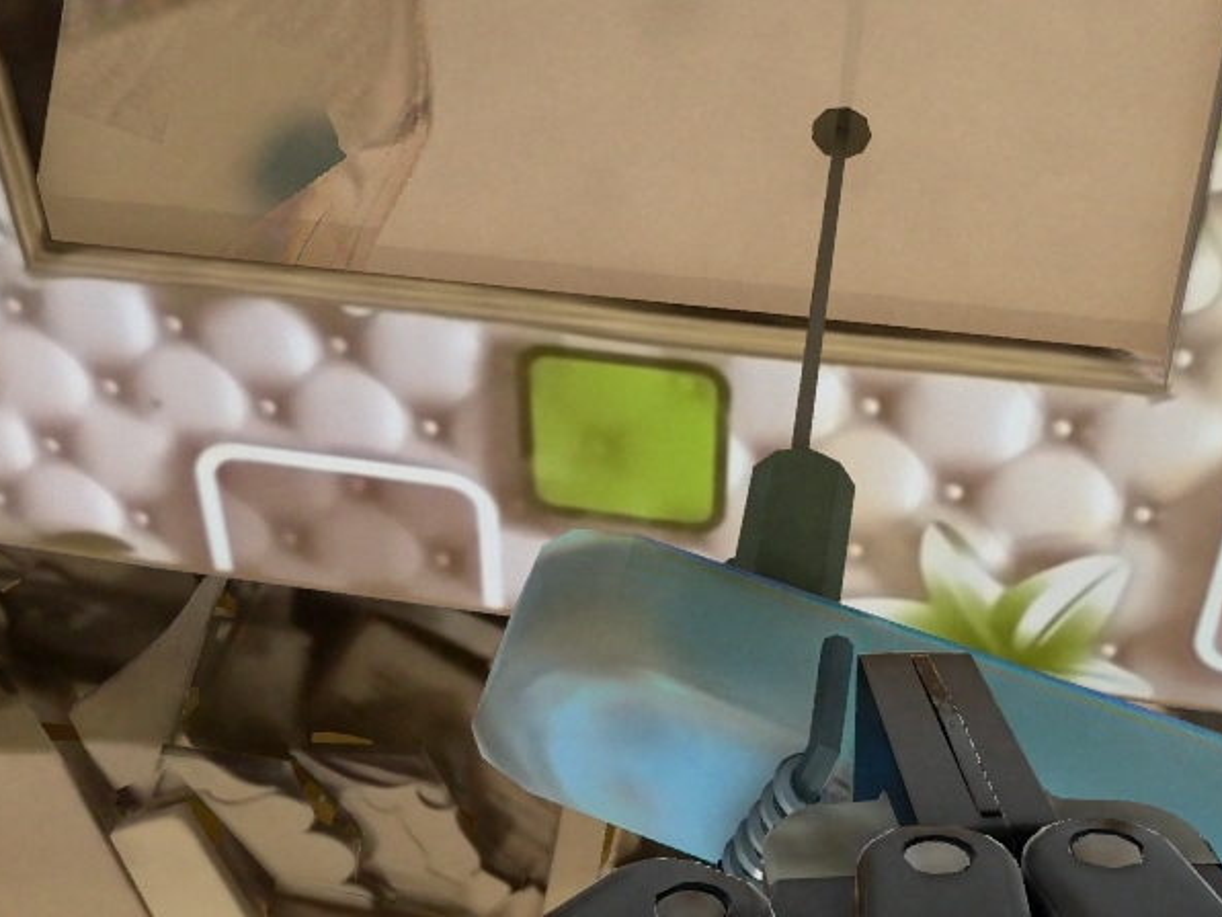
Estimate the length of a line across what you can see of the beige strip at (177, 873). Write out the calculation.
Actual size ≈ 5.9 cm
Edge pixels: (141, 896), (215, 851)
Apparent size = √((215 − 141)² + (896 − 851)²) = 87 px
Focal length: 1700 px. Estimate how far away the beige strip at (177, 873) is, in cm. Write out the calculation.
Depth = focal length × actual size ÷ apparent size = 1700 × 5.9 ÷ 87 = 115.3 cm
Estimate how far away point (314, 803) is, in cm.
118.2
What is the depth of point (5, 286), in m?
0.527
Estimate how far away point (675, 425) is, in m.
0.513
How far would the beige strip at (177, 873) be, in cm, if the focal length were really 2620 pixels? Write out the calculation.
Depth = focal length × actual size ÷ apparent size = 2620 × 5.9 ÷ 87 = 177.7 cm
